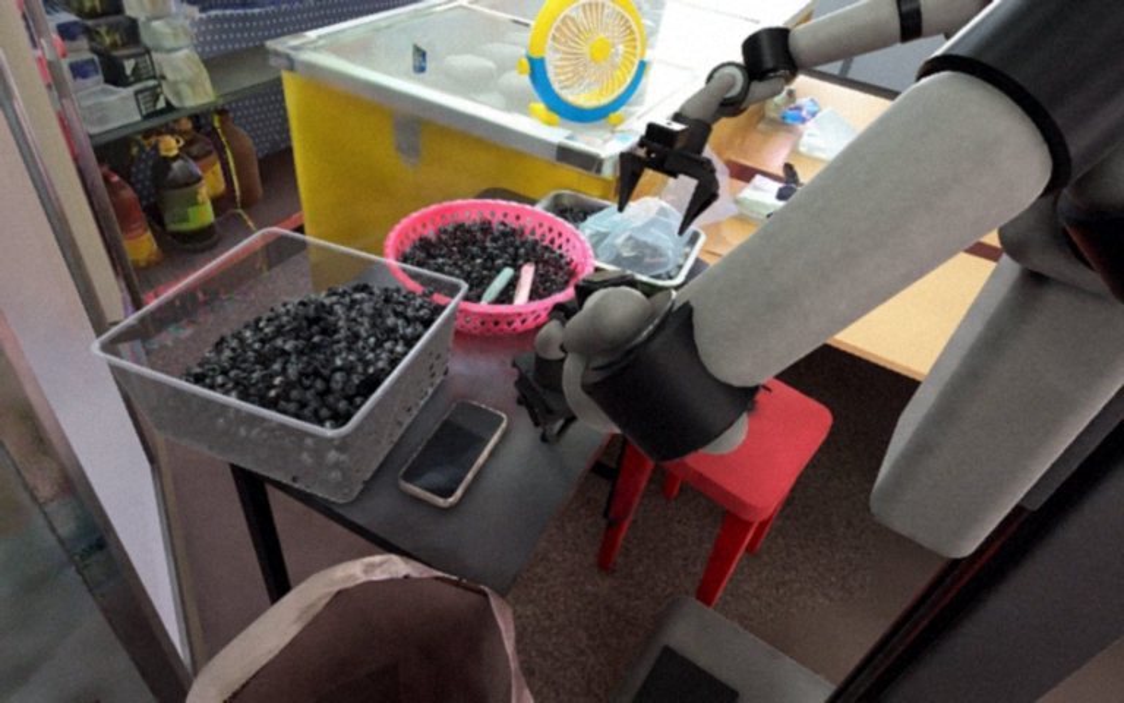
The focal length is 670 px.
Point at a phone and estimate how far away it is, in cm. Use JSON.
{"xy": [483, 426], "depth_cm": 85.2}
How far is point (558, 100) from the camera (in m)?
1.30
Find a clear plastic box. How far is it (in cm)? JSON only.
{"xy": [274, 252], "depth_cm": 92.6}
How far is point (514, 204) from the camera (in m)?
1.12
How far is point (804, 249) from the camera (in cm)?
31.7
